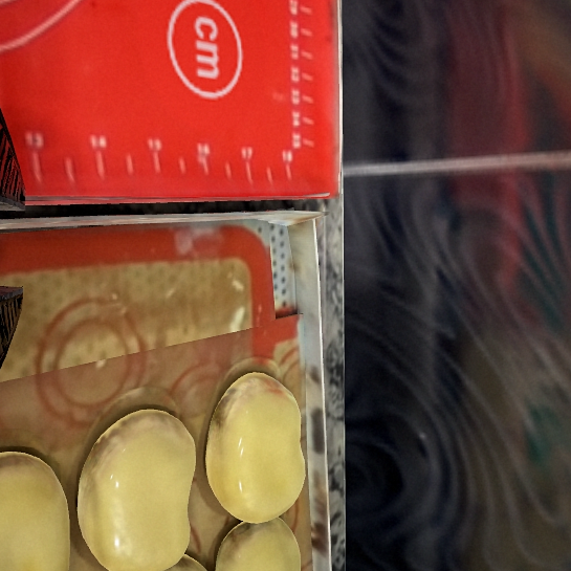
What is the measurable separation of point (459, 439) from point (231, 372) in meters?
0.13

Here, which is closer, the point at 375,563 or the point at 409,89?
the point at 409,89

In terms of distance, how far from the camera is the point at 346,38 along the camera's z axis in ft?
1.40

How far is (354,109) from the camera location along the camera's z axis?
0.43 m

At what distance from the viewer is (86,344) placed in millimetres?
283

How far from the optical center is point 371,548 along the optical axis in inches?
17.34

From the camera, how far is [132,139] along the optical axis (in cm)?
29.3

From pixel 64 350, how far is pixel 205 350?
0.07 meters

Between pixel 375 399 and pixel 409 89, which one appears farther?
pixel 375 399

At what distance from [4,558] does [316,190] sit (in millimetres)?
205

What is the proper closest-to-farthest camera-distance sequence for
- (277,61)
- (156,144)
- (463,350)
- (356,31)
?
(156,144)
(277,61)
(463,350)
(356,31)

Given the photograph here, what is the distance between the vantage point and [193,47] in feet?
1.03

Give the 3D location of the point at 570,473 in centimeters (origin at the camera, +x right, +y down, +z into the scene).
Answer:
(13.1, 8.6, 35.9)

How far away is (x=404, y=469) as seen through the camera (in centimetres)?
42.1

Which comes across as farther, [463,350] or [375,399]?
[375,399]

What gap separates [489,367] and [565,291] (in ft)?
0.18

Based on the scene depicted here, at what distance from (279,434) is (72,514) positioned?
0.09m

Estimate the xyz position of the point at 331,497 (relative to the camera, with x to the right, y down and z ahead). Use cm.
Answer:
(2.4, 10.9, 40.0)

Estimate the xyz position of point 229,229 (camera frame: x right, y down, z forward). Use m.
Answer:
(-0.024, -0.024, 0.334)

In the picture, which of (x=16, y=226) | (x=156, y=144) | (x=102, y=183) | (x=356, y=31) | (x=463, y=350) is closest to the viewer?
(x=16, y=226)

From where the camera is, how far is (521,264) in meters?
0.37

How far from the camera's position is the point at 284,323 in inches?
14.18

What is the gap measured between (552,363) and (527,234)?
0.199ft
